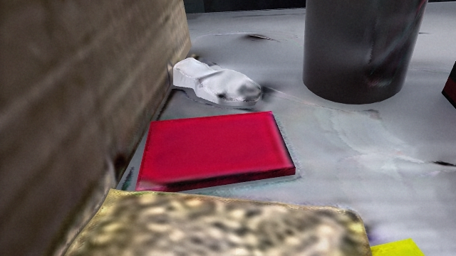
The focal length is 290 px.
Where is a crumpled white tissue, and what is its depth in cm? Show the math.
Pixel: (213, 88)
Endpoints: (210, 101), (220, 70)
Size in the image = √((220 - 210)² + (101 - 70)²) = 33 px
Real size ≈ 3.3 cm
Depth = focal length × real size / size in the image = 290 × 3.3 / 33 = 29.0 cm
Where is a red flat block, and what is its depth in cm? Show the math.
Pixel: (256, 135)
Endpoints: (141, 158), (286, 145)
Size in the image = √((286 - 141)² + (158 - 145)²) = 146 px
Real size ≈ 11.2 cm
Depth = focal length × real size / size in the image = 290 × 11.2 / 146 = 22.2 cm
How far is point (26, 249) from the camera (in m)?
0.13
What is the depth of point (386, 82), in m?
0.25
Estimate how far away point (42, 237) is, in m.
0.14
